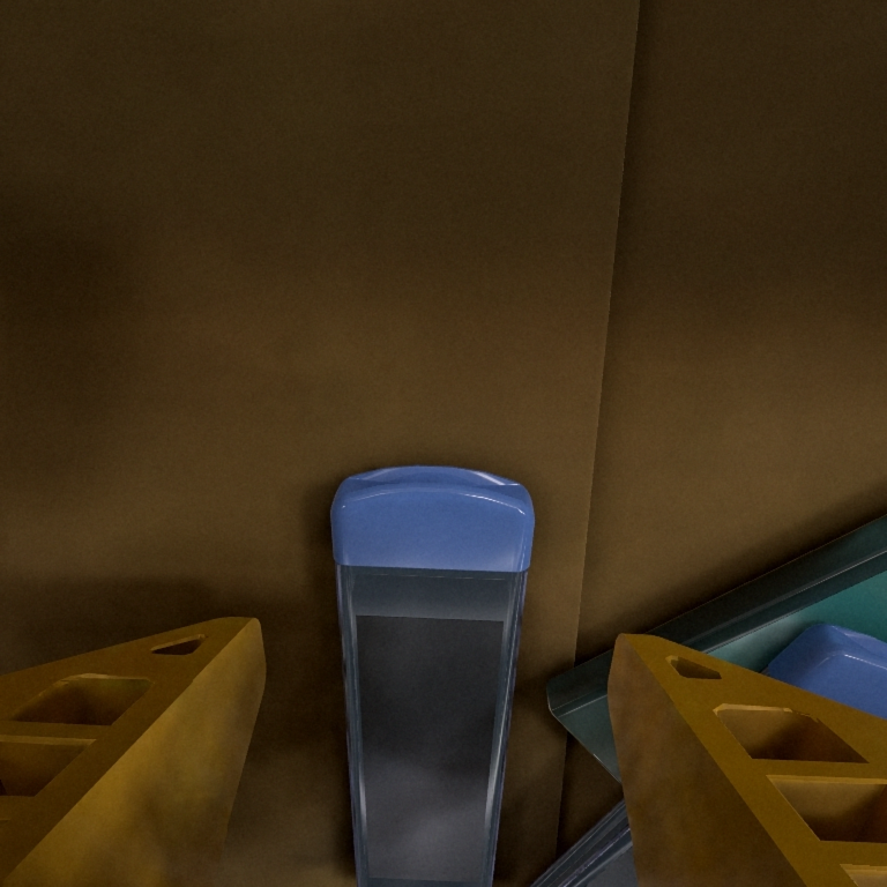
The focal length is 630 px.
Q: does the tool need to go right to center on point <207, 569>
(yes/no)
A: no
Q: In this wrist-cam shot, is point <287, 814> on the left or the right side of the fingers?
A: left
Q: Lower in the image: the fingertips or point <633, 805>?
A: point <633, 805>
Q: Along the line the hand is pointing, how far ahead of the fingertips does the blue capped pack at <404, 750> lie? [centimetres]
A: roughly 0.7 centimetres
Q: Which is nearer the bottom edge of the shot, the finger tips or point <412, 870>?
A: point <412, 870>
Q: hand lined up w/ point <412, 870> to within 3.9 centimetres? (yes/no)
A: no
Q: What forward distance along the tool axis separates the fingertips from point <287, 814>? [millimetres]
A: roughly 15 millimetres
